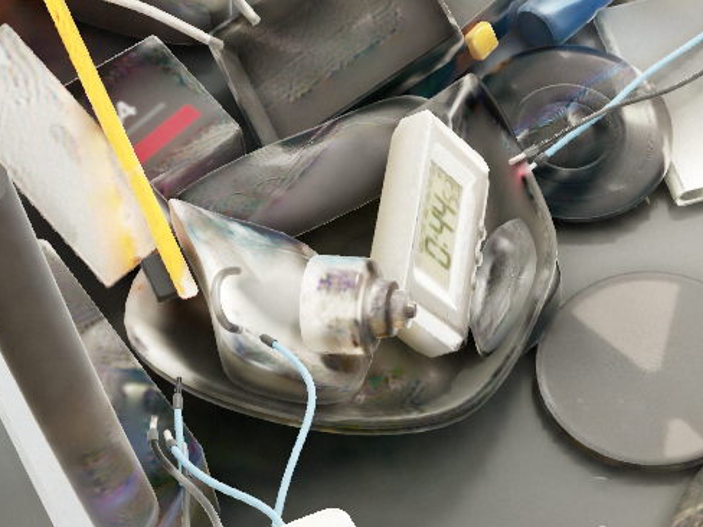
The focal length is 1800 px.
What is the distance between the camera and the socket box near x=323, y=523? Answer in cm. A rough figure will do. Format: JSON -> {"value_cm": 62}
Depth of the digital clock near x=412, y=225 from the viewer? Answer in cm. A rough figure will do. Format: JSON -> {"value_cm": 80}
How far away does the long thin yellow stick near x=107, y=117 sit from the point where this was shot? Answer in cm. A rough figure will do. Format: JSON -> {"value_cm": 83}
What's the camera's distance to the dark grey disc near x=654, y=366? Answer in cm. A rough figure will do. Format: JSON -> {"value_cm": 82}
how far is the spot at pixel x=661, y=344 from the socket box near x=323, y=523 in real life
Answer in cm. A rough figure will do. Format: JSON -> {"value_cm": 26}
